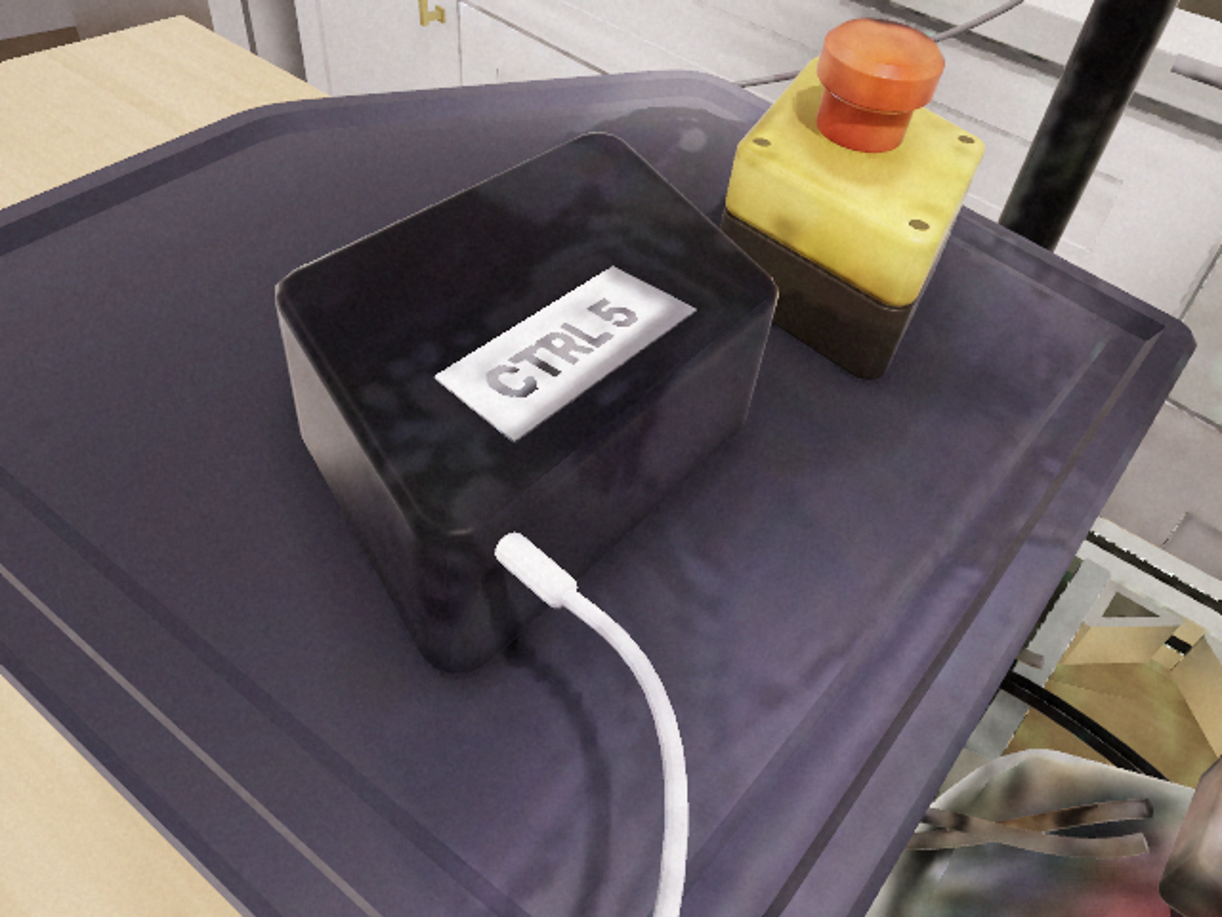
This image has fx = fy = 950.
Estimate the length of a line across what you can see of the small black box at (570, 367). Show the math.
True span: about 12.9 cm
Endpoints: (334, 498), (757, 265)
Span in pixels = sqrt((757 - 334)^2 + (498 - 265)^2) = 483 px
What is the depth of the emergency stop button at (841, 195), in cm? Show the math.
True span: about 10.3 cm
Endpoints: (780, 326), (920, 31)
Span in pixels = sqrt((920 - 780)^2 + (326 - 31)^2) = 327 px
Distance from the camera = focal length * true span / span in pixels = 950 * 10.3 / 327 = 29.9 cm
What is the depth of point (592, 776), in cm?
21.1
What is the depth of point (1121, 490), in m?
0.80
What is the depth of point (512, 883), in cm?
19.3
